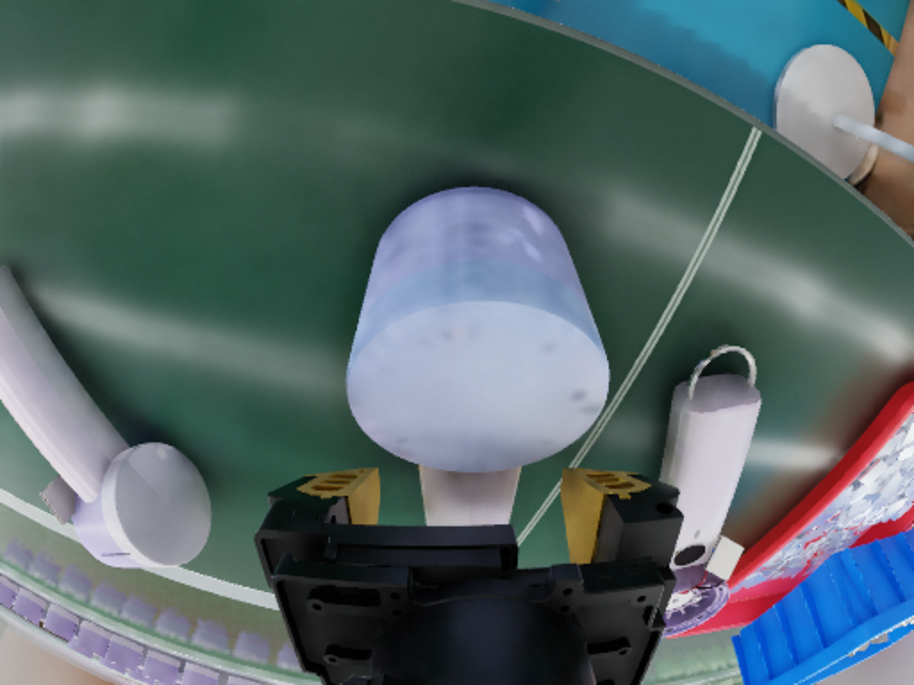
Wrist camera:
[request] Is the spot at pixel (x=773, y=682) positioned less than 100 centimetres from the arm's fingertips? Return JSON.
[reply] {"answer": true}
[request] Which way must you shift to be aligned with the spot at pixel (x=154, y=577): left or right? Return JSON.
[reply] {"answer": "left"}
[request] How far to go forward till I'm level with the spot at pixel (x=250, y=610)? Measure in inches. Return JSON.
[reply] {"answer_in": 5.1}
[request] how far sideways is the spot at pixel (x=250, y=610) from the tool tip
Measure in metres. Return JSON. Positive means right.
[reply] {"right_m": -0.219}
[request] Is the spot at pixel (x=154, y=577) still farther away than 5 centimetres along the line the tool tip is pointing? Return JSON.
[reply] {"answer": true}
